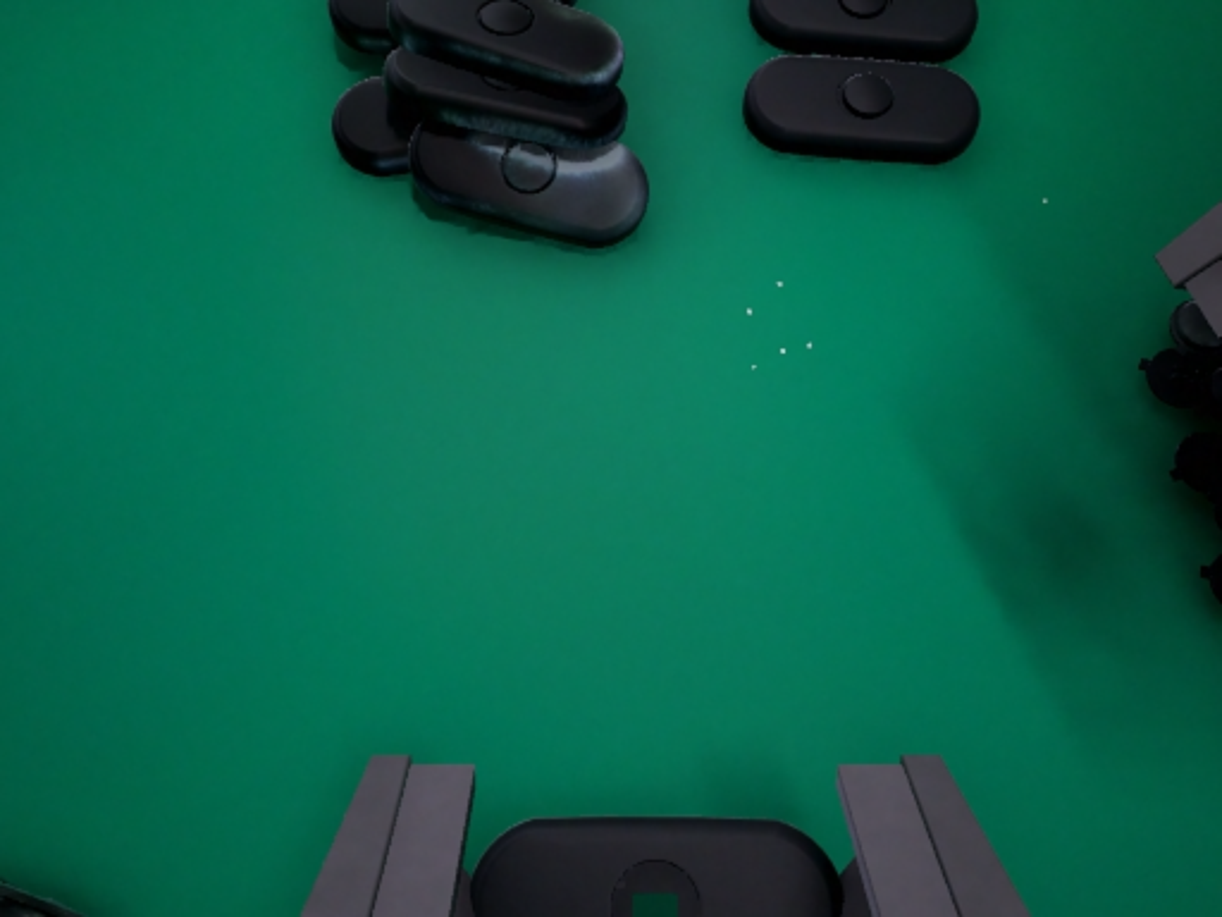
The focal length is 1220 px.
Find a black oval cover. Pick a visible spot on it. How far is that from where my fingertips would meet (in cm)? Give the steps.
Where the fingertips would meet: at (654, 833), depth ≈ 14.8 cm
Black oval cover: at (927, 122), depth ≈ 23.2 cm
Ahead = object depth - fingertip depth = 23.2 - 14.8 = 8.4 cm
Right of the fingertips ≈ 5.5 cm
Down from the fingertips ≈ -10.9 cm
Straight-line distance = sqrt(ahead^2 + right^2 + down^2) = sqrt(8.4^2 + 5.5^2 + (-10.9)^2) = 14.8 cm
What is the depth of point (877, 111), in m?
0.231
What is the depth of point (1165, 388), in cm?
21.6
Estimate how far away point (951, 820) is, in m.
0.132
